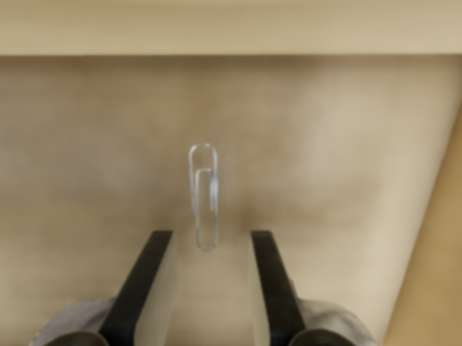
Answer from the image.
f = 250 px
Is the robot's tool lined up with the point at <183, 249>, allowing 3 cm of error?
yes
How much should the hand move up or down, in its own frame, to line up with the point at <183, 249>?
1.3 cm down
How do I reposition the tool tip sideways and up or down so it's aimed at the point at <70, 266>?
6.4 cm left, 2.2 cm down
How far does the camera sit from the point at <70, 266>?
11.0 cm
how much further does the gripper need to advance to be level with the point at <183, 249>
2.4 cm
